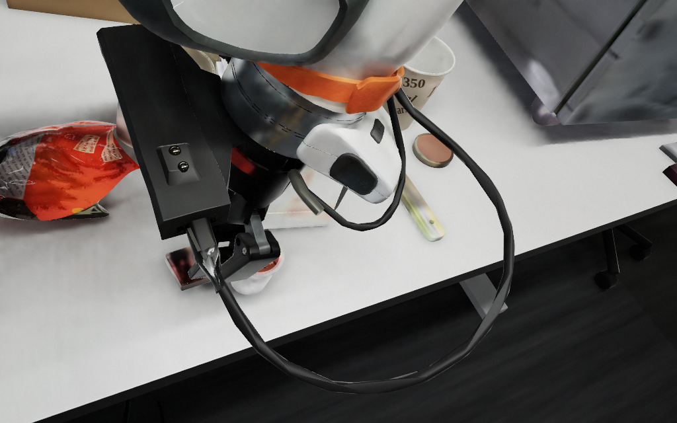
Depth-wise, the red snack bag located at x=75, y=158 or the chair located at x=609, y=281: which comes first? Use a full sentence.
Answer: Comparing how far the red snack bag located at x=75, y=158 and the chair located at x=609, y=281 are from the camera, the nearer is the red snack bag.
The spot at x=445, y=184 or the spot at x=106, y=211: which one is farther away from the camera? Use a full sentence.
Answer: As for the spot at x=445, y=184 and the spot at x=106, y=211, the farther away is the spot at x=445, y=184.
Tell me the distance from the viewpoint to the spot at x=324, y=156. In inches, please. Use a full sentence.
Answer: Along the camera's viewing axis, the spot at x=324, y=156 is 12.0 inches out.
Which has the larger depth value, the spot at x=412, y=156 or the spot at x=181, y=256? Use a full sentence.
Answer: Of the two, the spot at x=412, y=156 and the spot at x=181, y=256, the farther is the spot at x=412, y=156.
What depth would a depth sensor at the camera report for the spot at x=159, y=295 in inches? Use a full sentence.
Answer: Relative to the camera, the spot at x=159, y=295 sits at a depth of 18.3 inches.
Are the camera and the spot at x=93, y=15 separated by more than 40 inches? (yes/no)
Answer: no
